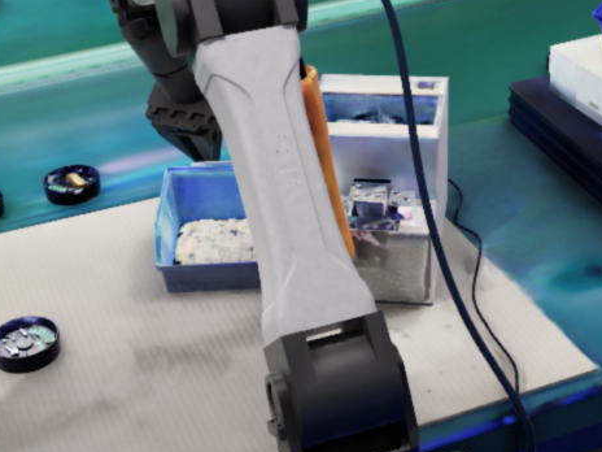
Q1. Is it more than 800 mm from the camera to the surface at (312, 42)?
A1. Yes

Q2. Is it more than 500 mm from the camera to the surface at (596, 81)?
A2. Yes

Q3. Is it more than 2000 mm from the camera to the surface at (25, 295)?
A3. No

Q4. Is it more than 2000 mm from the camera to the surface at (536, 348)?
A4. No

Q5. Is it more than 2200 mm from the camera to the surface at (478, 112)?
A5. No

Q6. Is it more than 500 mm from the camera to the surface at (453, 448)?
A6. Yes

